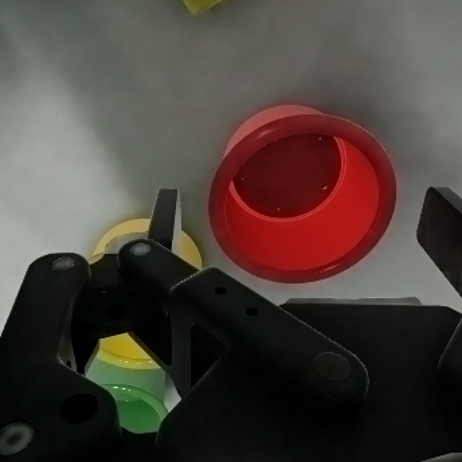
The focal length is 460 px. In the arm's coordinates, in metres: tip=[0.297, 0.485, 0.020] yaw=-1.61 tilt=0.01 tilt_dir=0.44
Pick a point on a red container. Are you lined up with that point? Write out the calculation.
Red container: pixel (280, 179)
Going straight down, the gripper lands at: (281, 164)
Gap right in the picture: about -0.001 m
Gap up in the picture: about -0.007 m
Picture right, in the arm's axes = (cos(yaw), sin(yaw)) = (cos(-1.61), sin(-1.61)) = (-0.039, -0.999)
Picture up, in the arm's axes = (-sin(yaw), cos(yaw)) = (0.999, -0.039)
Move = gap right * picture right + gap up * picture up = -0.001 * (-0.039, -0.999) + (-0.007) * (0.999, -0.039) = (-0.007, 0.001) m
Target = tip + move = (0.297, 0.485) + (-0.007, 0.001) = (0.290, 0.486) m
Distance to move = sqrt((-0.007)^2 + 0.001^2) = 0.007 m
Lined up (within 0.02 m)? 0.007 < 0.02, so yes
